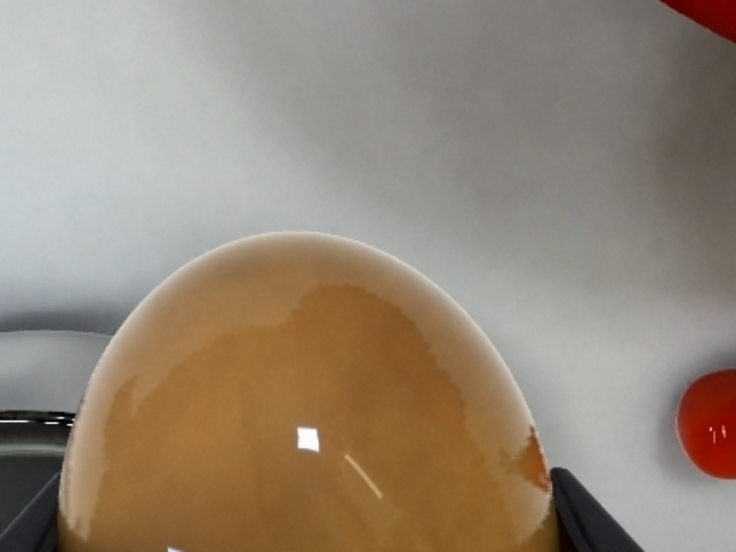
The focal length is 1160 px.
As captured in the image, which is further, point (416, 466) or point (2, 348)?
point (2, 348)

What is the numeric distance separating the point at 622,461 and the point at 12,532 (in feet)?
0.410

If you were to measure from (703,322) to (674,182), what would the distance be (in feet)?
0.090

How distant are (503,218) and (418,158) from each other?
0.016 m

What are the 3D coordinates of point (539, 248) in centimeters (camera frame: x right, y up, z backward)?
(2.5, 0.4, -16.9)

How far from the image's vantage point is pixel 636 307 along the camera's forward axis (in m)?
0.178

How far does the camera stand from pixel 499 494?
88mm

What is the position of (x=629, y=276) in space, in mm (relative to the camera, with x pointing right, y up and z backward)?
(38, 0, -174)

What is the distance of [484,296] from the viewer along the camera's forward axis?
0.572ft

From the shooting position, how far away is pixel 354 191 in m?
0.161

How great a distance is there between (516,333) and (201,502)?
0.342 ft

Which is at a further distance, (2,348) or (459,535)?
(2,348)

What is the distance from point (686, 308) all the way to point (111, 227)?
8.6 cm

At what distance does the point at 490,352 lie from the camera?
95 mm

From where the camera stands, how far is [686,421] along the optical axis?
18.1 cm

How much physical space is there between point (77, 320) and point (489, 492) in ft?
0.330

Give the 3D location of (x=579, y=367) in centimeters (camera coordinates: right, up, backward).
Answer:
(3.3, -1.4, -18.5)

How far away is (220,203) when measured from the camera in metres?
0.161

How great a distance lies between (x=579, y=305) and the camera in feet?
0.579

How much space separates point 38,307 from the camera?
0.170m
